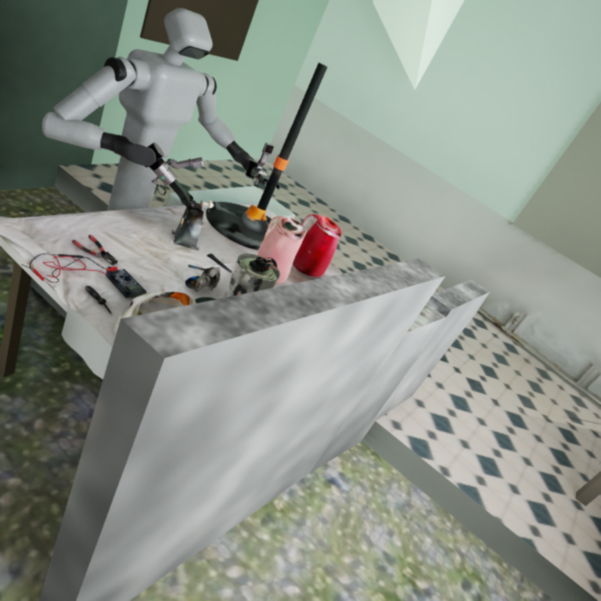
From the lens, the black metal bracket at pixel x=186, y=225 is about 1.98 meters away.
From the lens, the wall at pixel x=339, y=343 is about 1.39 meters away.
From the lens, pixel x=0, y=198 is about 2.95 meters away.
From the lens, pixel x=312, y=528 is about 2.03 meters away.
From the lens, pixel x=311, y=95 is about 2.08 meters away.
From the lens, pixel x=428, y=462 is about 2.43 meters away.
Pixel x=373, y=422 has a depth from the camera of 2.49 meters.
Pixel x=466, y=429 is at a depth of 2.79 meters.
